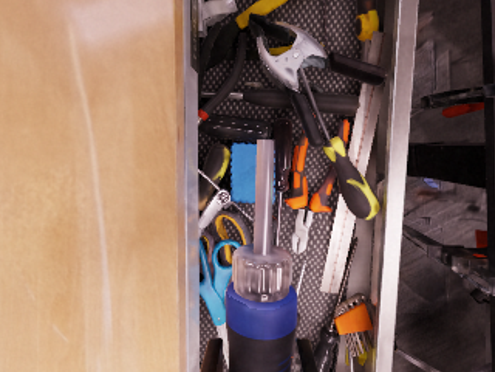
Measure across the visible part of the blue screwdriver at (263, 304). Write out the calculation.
Physical span ≈ 3.1 cm
Edge pixels: (225, 304), (296, 304)
Span in the image = 296 - 225 = 71 px
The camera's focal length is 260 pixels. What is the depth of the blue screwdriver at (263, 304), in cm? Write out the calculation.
Depth = focal length * physical span / span in the image = 260 * 3.1 / 71 = 11.4 cm
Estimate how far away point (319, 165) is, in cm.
30.9
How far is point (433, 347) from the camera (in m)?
1.136
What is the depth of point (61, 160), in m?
0.190
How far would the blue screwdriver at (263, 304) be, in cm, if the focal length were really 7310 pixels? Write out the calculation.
Depth = focal length * physical span / span in the image = 7310 * 3.1 / 71 = 319.2 cm
